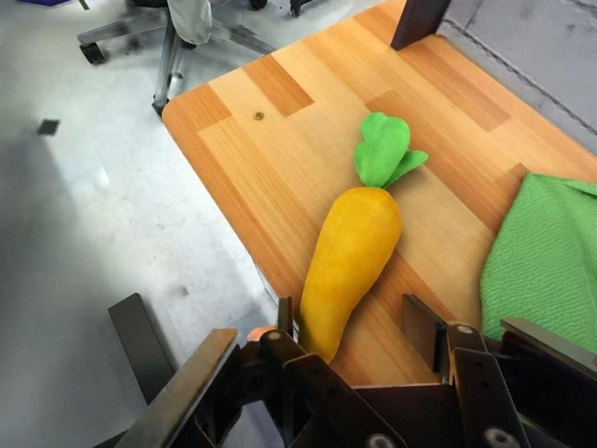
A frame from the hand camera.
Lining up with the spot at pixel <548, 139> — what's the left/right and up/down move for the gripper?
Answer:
right: 0.166 meters and up: 0.100 meters
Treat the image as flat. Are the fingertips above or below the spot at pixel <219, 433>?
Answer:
above
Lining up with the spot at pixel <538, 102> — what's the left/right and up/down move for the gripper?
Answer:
right: 0.164 meters and up: 0.128 meters
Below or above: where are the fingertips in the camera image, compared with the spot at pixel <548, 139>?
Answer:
below
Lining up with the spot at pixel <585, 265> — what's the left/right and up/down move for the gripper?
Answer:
right: 0.147 meters and up: 0.019 meters
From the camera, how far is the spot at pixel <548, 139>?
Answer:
0.222 meters
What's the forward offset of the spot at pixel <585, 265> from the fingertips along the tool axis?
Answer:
0.010 meters
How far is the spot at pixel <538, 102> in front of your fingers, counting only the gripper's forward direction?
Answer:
0.079 meters
